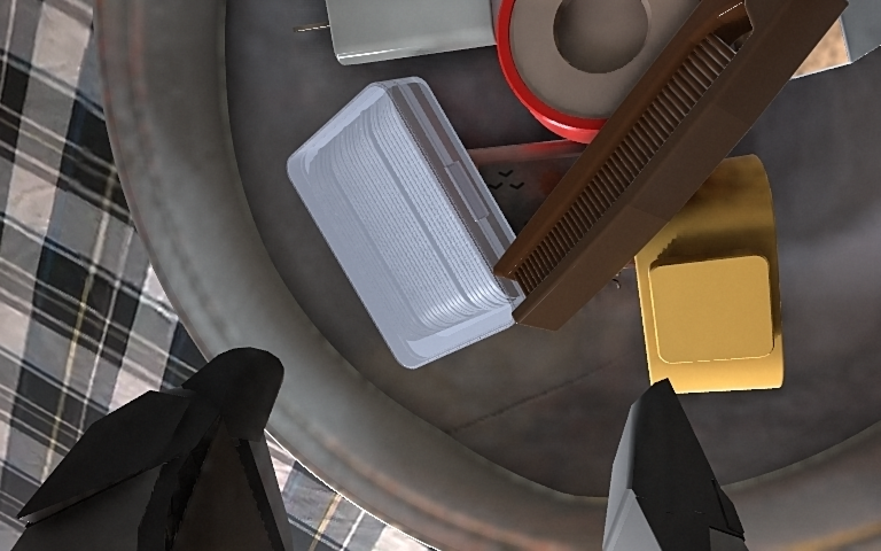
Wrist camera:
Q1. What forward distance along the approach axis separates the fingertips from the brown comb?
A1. 4 cm

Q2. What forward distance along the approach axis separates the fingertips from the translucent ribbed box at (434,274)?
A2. 7 cm

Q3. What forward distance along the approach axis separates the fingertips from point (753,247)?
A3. 5 cm

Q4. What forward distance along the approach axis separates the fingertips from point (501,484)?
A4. 5 cm

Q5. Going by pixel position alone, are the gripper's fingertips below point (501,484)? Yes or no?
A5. no

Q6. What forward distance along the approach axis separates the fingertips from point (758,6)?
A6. 6 cm

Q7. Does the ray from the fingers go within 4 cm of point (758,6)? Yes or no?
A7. no

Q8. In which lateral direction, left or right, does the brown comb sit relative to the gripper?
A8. right

